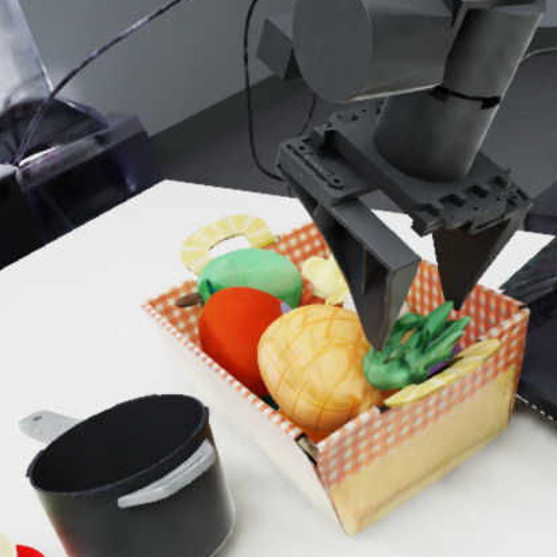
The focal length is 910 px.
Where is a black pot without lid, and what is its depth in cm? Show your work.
Location: (133, 480)
Edge pixels: (38, 499), (223, 472)
Size in pixels = √((223 - 38)² + (499 - 472)²) = 187 px
Physical size ≈ 11.1 cm
Depth = focal length · physical size / size in pixels = 910 · 11.1 / 187 = 54.0 cm
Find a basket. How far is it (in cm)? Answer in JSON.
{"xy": [437, 419], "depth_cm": 58.2}
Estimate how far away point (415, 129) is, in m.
0.468
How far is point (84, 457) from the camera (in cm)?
62.1
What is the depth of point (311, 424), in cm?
56.9
